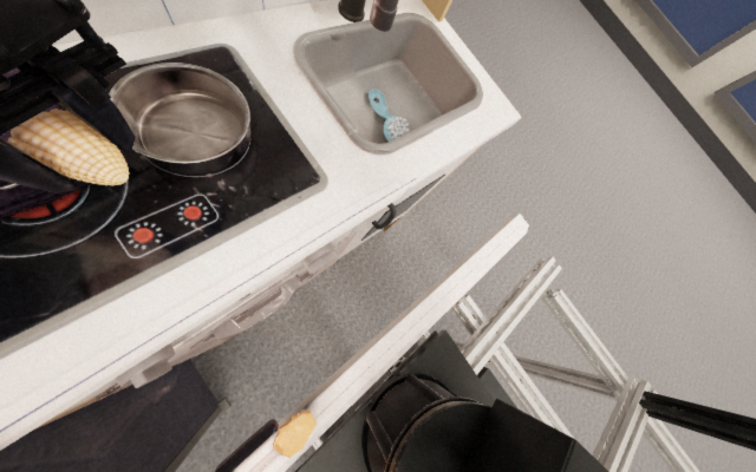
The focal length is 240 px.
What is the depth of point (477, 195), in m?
1.16
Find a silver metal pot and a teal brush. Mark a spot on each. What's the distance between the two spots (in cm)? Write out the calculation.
Silver metal pot: pixel (202, 137), depth ≈ 22.6 cm
Teal brush: pixel (389, 129), depth ≈ 36.0 cm
Gap in the image plane ≈ 19.4 cm
Depth gap = 36.0 − 22.6 = 13.4 cm
Total distance = √(gap in the image plane² + depth gap²) = √(19.4² + 13.4²) = 23.6 cm
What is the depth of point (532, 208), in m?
1.25
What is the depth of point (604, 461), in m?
0.27
